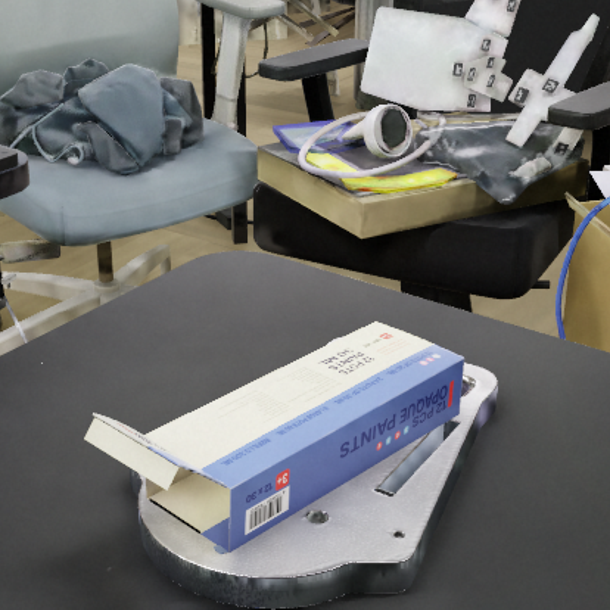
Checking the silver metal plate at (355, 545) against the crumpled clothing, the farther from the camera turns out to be the crumpled clothing.
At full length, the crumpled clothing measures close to 0.38 m.
